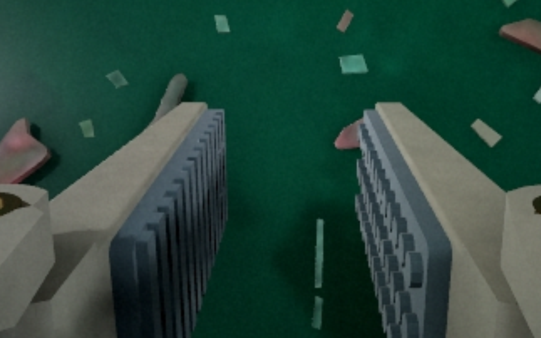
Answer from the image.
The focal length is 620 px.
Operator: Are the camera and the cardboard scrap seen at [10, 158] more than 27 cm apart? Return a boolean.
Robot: False
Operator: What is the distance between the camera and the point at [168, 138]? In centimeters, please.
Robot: About 8.1 cm.
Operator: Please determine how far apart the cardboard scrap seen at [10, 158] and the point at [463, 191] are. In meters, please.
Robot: About 0.099 m.
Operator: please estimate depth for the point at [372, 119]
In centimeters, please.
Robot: About 9.3 cm.
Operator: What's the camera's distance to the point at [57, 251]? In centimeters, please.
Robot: About 4.6 cm.
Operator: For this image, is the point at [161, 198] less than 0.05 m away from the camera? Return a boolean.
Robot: False
